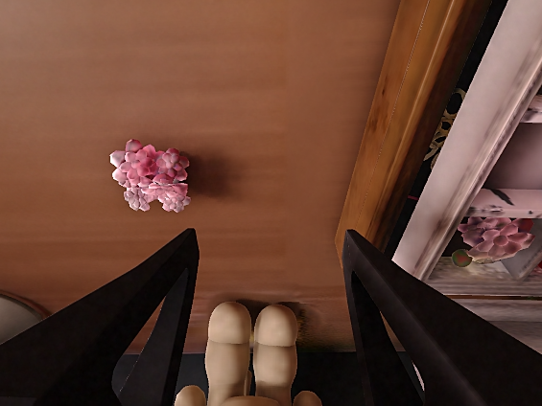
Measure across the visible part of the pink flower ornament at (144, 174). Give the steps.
Actual span ≈ 3.8 cm
Endpoints: (112, 173), (186, 177)
Span in pixels = sqrt((186 - 112)^2 + (177 - 173)^2) = 74 px
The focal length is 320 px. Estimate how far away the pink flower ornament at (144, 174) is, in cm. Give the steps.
Distance from the camera = focal length * actual span / span in pixels = 320 * 3.8 / 74 = 16.4 cm
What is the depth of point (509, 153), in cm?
13.8
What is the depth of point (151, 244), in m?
0.248
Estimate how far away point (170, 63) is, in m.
0.163
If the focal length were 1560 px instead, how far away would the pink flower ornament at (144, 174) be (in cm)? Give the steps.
Distance from the camera = focal length * actual span / span in pixels = 1560 * 3.8 / 74 = 80.1 cm
